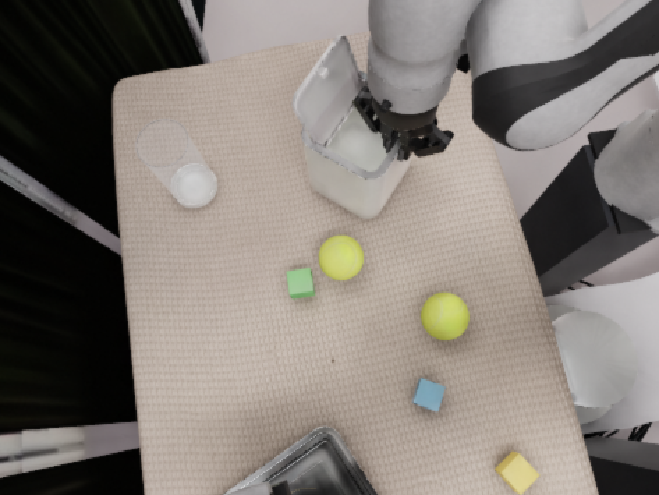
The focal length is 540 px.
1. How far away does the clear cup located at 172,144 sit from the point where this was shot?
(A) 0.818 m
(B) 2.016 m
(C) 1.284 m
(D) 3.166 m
A
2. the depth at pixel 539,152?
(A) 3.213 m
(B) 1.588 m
B
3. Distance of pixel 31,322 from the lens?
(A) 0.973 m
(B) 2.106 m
A
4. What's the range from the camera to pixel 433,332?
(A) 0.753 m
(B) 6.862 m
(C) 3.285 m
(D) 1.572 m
A
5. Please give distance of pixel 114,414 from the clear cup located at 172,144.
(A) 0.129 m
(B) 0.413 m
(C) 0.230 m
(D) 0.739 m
D
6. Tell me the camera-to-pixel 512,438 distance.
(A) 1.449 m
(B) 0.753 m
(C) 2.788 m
B
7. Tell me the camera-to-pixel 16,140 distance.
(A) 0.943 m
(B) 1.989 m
A
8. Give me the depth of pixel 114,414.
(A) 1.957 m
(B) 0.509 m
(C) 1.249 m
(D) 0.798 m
C
